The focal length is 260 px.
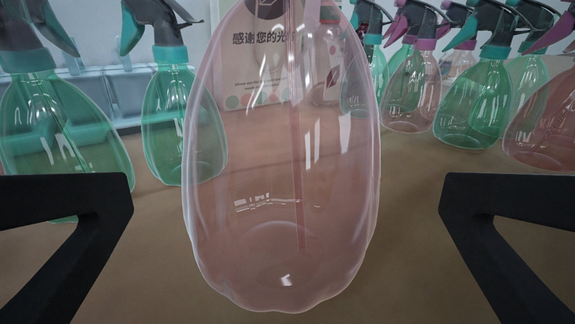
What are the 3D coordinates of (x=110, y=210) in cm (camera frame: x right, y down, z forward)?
(-5.0, 1.4, 7.3)

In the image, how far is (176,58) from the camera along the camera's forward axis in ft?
0.78

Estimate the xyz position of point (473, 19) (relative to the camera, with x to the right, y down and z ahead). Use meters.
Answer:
(0.242, -0.185, 0.336)

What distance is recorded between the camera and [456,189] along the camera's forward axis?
0.07m

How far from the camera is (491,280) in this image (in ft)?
0.21

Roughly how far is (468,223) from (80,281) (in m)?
0.10

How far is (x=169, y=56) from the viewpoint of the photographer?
23.4 cm

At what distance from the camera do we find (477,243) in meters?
0.07

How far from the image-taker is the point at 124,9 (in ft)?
0.77

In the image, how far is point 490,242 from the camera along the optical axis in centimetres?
6.5

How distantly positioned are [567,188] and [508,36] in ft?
1.26

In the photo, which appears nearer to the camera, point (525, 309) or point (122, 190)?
point (525, 309)

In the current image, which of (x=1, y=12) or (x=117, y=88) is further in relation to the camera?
(x=117, y=88)

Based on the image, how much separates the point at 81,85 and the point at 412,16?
0.48m

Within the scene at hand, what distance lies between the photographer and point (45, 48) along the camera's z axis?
0.20 meters

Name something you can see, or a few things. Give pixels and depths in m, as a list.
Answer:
- green spray bottle (471, 103): 0.340 m
- pink spray bottle (274, 230): 0.081 m

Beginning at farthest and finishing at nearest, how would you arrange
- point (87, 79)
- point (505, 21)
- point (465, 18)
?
point (465, 18)
point (87, 79)
point (505, 21)

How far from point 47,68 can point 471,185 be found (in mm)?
274
